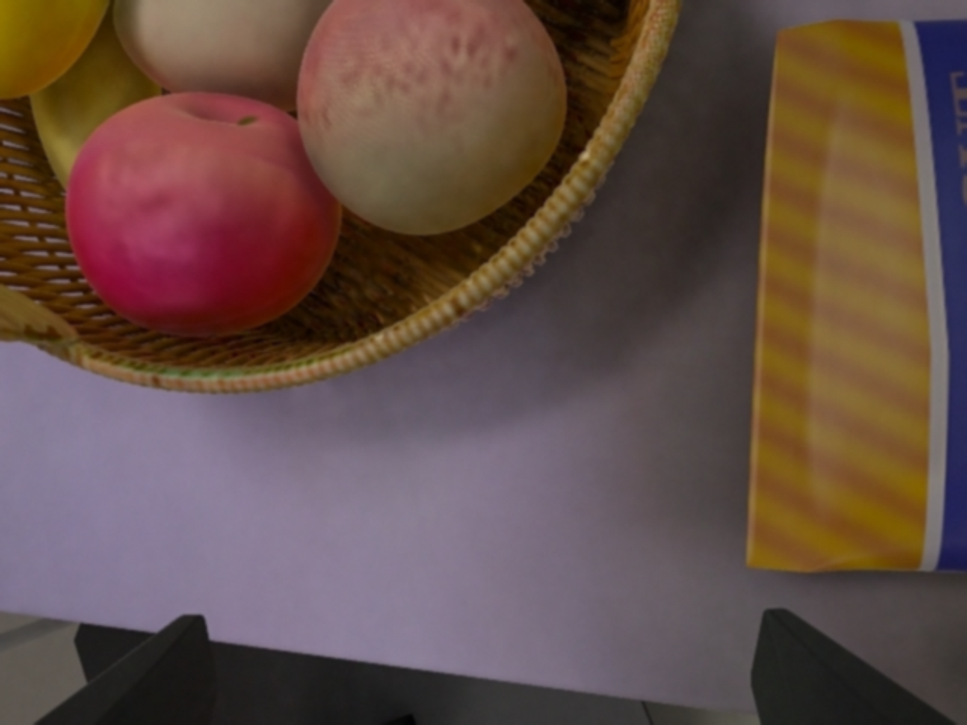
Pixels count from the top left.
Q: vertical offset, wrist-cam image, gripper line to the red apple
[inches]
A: up 0.8 in
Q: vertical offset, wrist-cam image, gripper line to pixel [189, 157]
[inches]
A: up 1.7 in
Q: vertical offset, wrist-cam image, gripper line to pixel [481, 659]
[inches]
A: down 5.1 in
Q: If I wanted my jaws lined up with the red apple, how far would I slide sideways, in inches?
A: left 2.8 in
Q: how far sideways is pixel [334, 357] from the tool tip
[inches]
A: left 1.5 in
